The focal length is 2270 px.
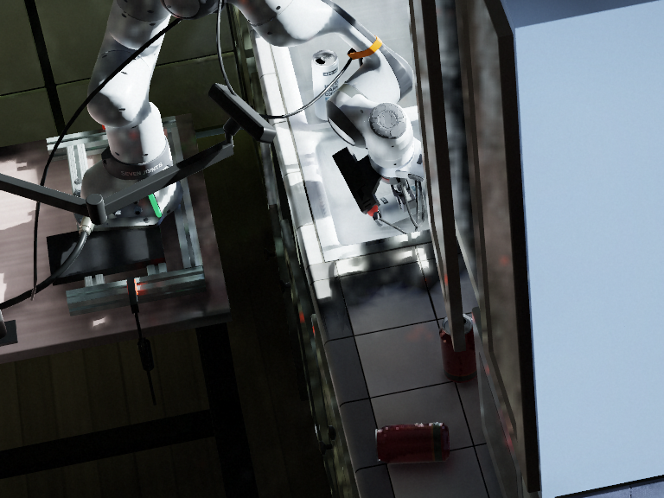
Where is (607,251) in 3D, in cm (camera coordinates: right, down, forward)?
(35.8, 0.3, 294.7)

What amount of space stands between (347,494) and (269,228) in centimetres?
162.4

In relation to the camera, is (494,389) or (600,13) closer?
(600,13)

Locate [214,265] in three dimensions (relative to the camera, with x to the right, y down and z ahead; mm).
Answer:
(-233, 34, 4522)

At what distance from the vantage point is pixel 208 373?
16.155 feet

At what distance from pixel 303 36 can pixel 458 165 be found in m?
0.74

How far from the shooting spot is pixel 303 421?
17.006ft

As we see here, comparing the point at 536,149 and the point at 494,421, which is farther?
the point at 494,421

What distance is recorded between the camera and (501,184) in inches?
114.34

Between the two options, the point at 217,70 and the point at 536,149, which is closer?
the point at 536,149

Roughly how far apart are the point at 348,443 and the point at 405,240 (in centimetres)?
49.5

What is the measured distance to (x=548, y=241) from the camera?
9.569 ft

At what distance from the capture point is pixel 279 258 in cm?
478.4

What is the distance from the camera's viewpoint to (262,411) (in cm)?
521.7

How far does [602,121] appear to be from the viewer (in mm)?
2791

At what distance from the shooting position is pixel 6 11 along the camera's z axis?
543.6 cm

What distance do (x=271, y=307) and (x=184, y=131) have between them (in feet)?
2.53
